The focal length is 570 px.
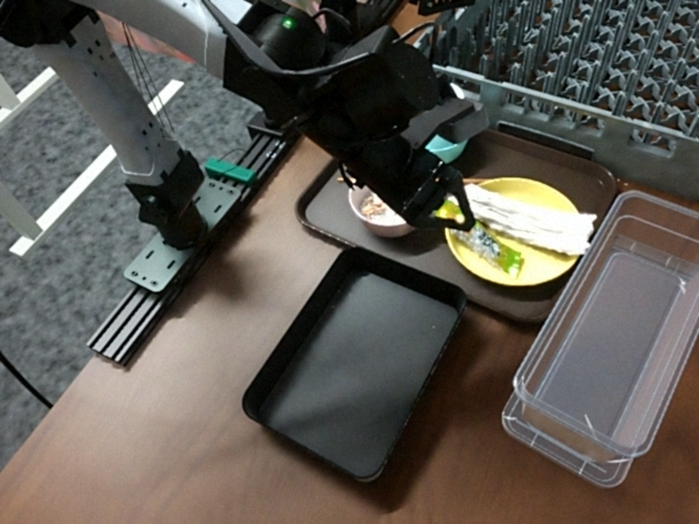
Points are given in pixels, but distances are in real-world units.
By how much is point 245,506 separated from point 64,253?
1.527 m

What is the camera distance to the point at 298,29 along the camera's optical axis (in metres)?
0.474

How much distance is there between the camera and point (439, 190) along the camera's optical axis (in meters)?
0.537

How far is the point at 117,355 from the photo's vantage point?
0.758m

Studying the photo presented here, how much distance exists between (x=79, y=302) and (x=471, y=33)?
141.9 cm

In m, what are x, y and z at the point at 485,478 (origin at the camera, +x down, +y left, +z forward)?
(0.240, -0.150, 0.632)

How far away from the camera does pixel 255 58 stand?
0.433 metres

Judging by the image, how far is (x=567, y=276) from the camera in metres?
0.750

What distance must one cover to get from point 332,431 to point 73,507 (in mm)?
313

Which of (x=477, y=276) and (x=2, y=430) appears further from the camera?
(x=2, y=430)

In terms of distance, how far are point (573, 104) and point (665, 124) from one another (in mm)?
193

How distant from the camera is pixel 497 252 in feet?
2.545

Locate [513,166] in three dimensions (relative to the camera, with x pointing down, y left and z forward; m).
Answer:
(-0.146, -0.253, 0.879)

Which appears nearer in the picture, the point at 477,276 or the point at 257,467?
the point at 257,467

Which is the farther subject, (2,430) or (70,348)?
(70,348)

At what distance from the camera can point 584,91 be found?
841 millimetres

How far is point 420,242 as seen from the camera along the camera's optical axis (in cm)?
81.8

